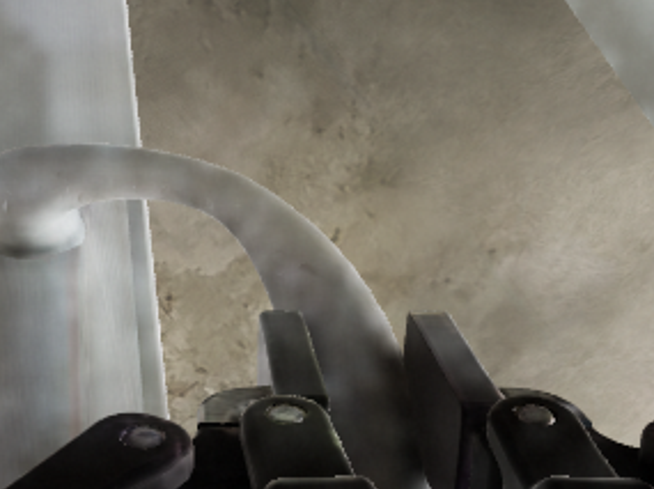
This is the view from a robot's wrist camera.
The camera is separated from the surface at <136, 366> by 216 mm.
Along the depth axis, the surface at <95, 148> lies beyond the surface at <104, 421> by 92 mm.
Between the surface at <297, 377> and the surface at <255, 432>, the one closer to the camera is the surface at <255, 432>.
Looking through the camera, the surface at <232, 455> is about 122 mm away.
